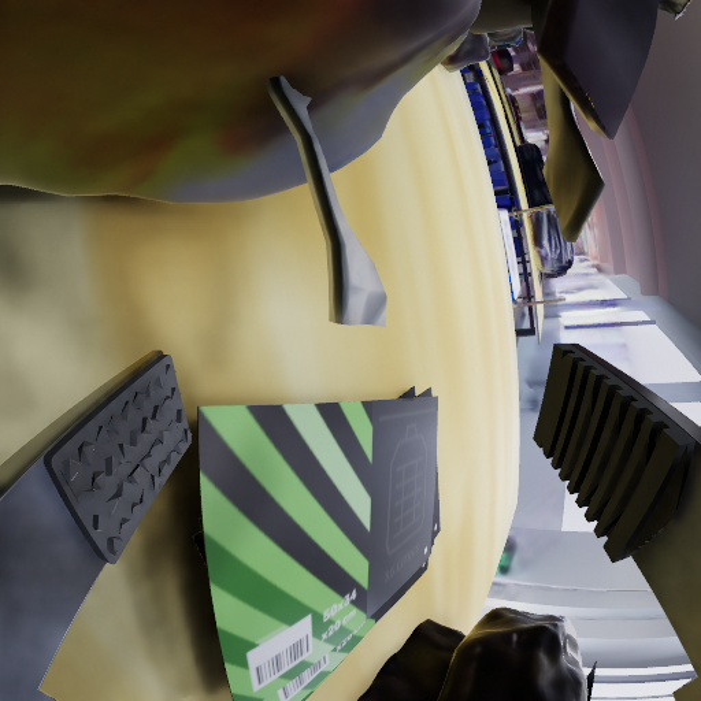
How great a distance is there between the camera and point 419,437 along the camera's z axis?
22.6 centimetres

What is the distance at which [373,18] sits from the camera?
0.104 feet

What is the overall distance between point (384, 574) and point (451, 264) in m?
0.321

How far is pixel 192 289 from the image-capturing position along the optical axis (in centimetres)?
11.9

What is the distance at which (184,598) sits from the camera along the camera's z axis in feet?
0.330

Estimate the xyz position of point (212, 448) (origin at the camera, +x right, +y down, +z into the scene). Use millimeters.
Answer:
(-41, 30, 96)

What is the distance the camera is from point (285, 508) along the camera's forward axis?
0.393 feet

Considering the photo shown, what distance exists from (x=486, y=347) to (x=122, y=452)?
20.83 inches

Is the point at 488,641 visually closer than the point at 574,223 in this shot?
No

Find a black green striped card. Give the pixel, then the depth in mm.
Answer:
(364, 519), 165 mm

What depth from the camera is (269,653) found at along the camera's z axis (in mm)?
101

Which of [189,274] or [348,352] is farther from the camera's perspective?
[348,352]

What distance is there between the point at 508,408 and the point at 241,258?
2.298ft

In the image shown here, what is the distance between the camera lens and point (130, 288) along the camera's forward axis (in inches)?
3.86

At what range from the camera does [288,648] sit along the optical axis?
11.0 centimetres

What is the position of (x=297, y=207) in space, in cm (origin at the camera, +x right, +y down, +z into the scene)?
(-2.7, -7.4, 16.8)

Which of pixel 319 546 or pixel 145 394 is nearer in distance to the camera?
pixel 145 394

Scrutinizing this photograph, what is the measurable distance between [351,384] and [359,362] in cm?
1.6
